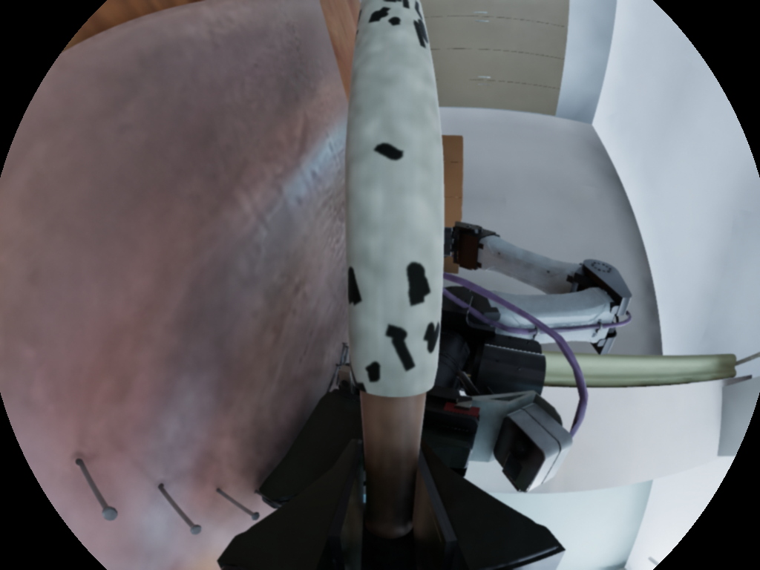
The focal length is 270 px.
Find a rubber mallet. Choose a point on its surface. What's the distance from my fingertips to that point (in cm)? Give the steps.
Where the fingertips would meet: at (387, 462), depth ≈ 10.5 cm
Rubber mallet: at (392, 139), depth ≈ 6.4 cm
Forward = object depth - fingertip depth = 6.4 - 10.5 = -4.1 cm
Right of the fingertips ≈ 0.0 cm
Down from the fingertips ≈ -11.8 cm
Distance = √(forward² + right² + down²) = √((-4.1)² + 0.0² + (-11.8)²) = 12.5 cm
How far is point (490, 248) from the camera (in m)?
0.466
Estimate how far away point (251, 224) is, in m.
0.112
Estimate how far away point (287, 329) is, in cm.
14.8
